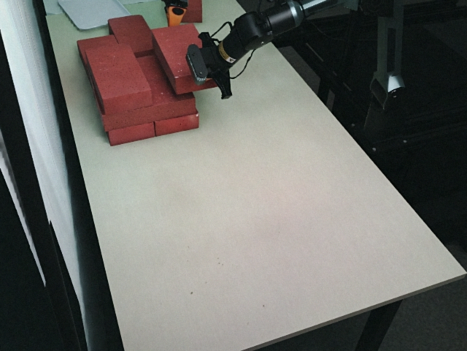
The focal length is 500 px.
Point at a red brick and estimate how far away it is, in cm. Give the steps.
Position in the image: (125, 87)
Opposite edges: (94, 86), (141, 69)
Size in the image = √((141 - 94)² + (86 - 69)²) = 50 px
Real size ≈ 12.4 cm
Distance from the camera = focal length × real size / size in the image = 500 × 12.4 / 50 = 124.0 cm
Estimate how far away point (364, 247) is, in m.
1.076
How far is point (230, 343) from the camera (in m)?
0.907
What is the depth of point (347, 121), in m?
1.833
